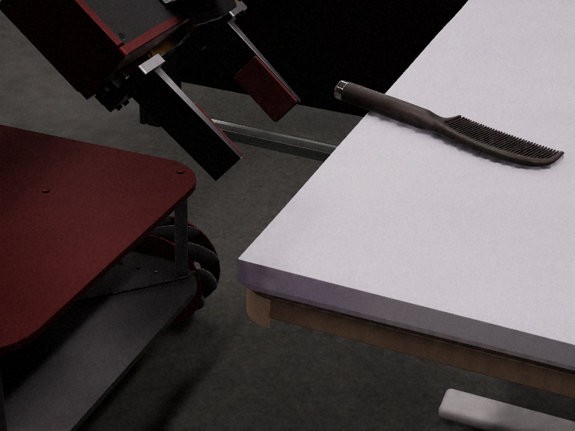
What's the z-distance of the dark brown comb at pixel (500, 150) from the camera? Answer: approximately 0.8 metres
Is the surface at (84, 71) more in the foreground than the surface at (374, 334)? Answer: yes
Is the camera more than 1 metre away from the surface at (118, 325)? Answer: yes
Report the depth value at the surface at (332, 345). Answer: approximately 1.7 metres
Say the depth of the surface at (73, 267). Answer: approximately 1.2 metres
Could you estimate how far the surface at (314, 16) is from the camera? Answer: approximately 2.2 metres
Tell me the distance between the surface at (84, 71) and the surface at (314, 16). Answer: approximately 1.7 metres
